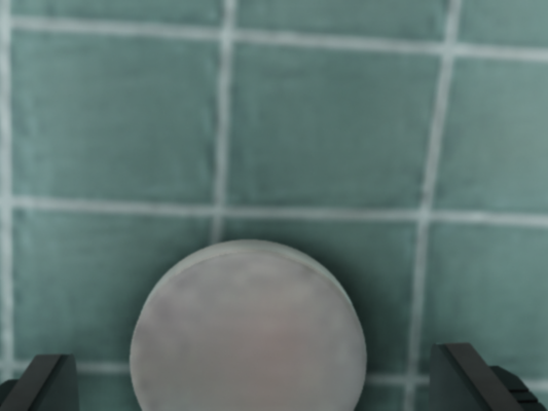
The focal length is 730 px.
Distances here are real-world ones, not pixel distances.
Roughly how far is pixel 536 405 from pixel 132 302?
0.289 ft

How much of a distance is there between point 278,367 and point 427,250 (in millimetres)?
43

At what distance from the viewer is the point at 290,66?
6.16 inches

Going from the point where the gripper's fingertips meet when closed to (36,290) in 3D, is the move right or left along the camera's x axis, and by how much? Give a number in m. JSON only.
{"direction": "left", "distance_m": 0.050}

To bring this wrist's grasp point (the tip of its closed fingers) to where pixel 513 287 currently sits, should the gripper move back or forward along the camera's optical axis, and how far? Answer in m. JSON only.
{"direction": "forward", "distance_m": 0.019}

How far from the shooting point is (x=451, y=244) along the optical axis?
0.166 m

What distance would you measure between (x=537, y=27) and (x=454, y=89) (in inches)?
0.85

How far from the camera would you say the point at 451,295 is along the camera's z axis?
0.553ft

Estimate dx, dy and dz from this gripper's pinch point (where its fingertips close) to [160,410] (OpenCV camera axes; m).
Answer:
(-0.021, 0.008, 0.012)

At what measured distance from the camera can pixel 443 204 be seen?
16.4 centimetres

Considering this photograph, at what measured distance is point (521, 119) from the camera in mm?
161

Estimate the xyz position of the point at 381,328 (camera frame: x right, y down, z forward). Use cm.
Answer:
(2.5, 2.9, 17.0)

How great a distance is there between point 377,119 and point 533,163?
0.036 metres

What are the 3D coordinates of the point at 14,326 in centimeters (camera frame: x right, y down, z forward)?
(-6.0, 2.8, 16.6)

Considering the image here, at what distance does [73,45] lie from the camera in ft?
0.504

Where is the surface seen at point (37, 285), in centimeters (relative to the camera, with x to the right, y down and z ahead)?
(-5.4, 1.8, 16.4)

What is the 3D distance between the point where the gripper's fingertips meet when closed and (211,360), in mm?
14

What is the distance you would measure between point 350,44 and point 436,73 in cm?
2.0

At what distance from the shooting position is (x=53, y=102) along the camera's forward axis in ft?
0.511

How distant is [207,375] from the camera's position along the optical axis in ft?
0.525

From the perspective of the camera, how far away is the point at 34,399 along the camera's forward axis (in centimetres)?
12.3

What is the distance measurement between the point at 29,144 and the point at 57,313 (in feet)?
0.129
